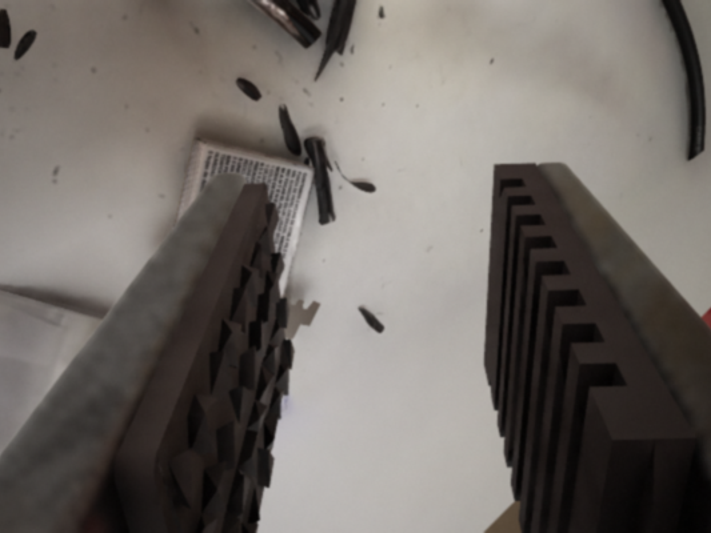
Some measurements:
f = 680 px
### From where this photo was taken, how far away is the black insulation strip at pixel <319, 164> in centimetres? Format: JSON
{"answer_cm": 16.3}

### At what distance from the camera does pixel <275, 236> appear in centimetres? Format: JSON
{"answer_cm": 15.6}

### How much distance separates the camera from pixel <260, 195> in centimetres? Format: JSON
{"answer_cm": 6.3}

